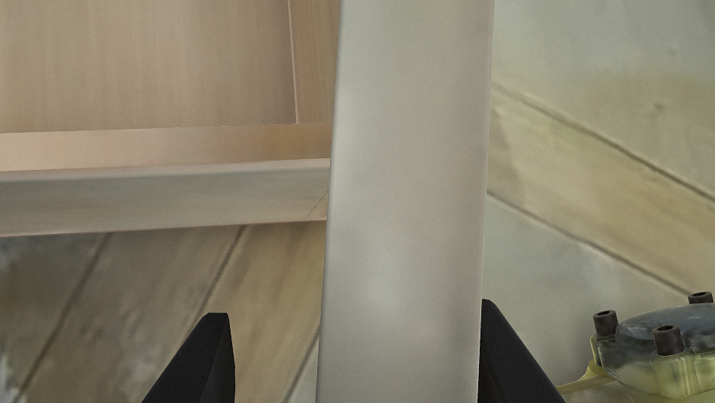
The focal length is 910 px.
Of the spot at pixel column 541, row 387 and the spot at pixel column 653, row 316, the one nearer the lens is the spot at pixel column 541, row 387.
The photo places the spot at pixel column 342, row 225 at a depth of 9.4 centimeters.
The camera is separated from the spot at pixel column 143, row 10 by 31.8 centimeters.
The distance separating the spot at pixel column 467, row 68 and the spot at pixel column 653, row 316 is roughly 22.3 centimeters.
Between the spot at pixel column 135, row 107 and the spot at pixel column 467, row 68, the object deeper in the scene is the spot at pixel column 135, row 107.
Measured point to point, the spot at pixel column 541, row 387 and the spot at pixel column 143, row 10 are 25.4 centimeters apart.
The estimated depth of the spot at pixel column 109, row 89 from the camera is 31.1 centimeters.
Straight-line distance, the spot at pixel column 135, row 107 to the spot at pixel column 109, row 89: 1.1 centimeters.
